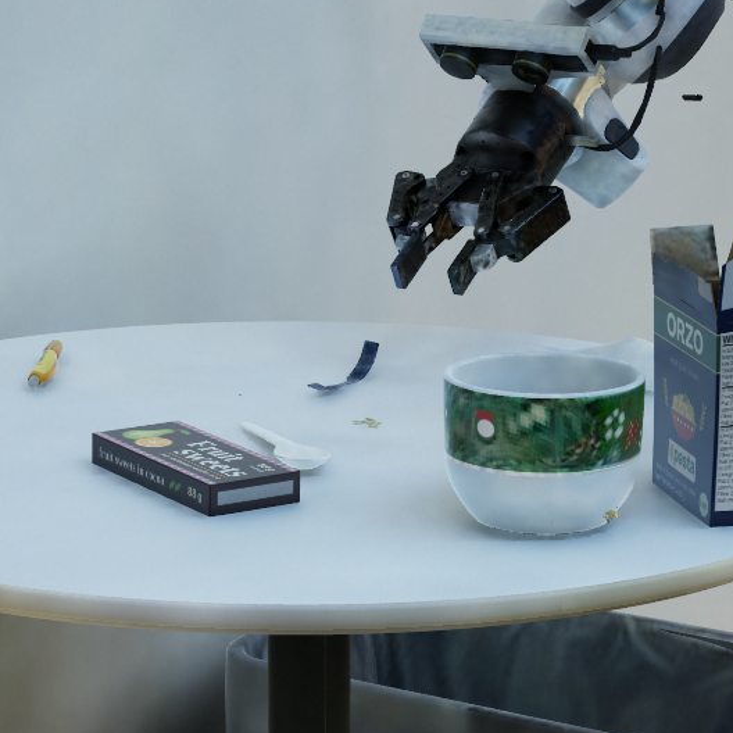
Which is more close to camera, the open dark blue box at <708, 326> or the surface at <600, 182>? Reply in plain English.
I'd say the open dark blue box at <708, 326>.

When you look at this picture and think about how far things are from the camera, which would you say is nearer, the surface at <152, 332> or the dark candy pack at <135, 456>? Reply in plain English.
The dark candy pack at <135, 456>, it seems.

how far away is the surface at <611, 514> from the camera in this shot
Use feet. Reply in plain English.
6.3 ft, roughly.

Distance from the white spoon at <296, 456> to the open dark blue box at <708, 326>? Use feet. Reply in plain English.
They're about 1.0 ft apart.

